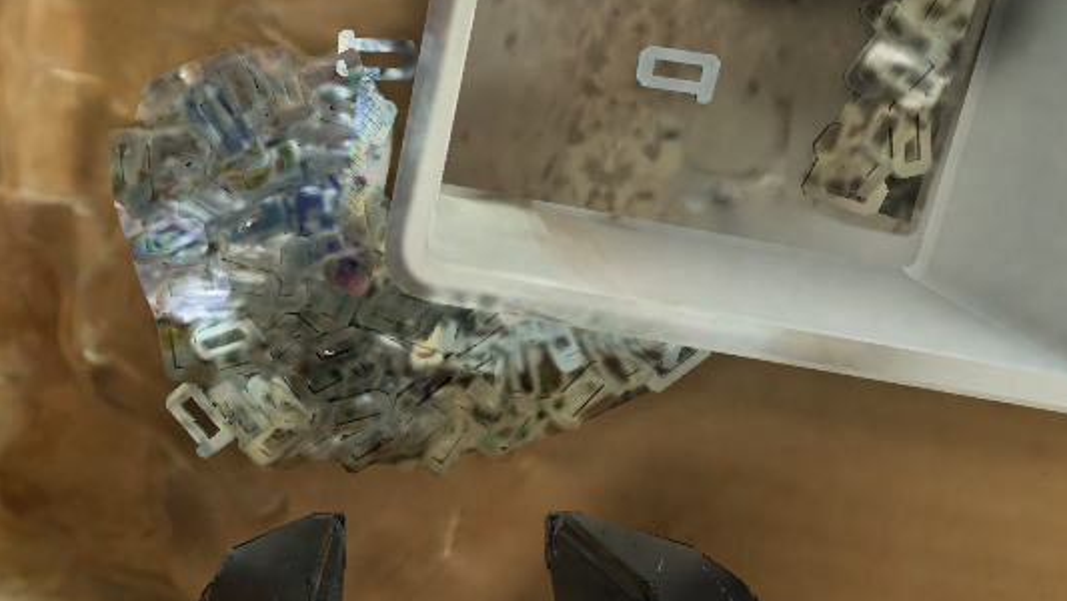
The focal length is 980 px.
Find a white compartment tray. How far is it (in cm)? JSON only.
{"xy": [617, 201], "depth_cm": 14.6}
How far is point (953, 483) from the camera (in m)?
0.159
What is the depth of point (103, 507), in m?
0.156
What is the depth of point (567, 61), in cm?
14.2
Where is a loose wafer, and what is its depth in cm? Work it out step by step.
Pixel: (645, 65)
Opposite edges: (637, 60), (716, 81)
Size in pixels = √((716 − 637)² + (81 − 60)²) = 82 px
Actual size ≈ 1.2 cm
Distance from the camera = focal length × actual size / size in pixels = 980 × 1.2 / 82 = 14.3 cm
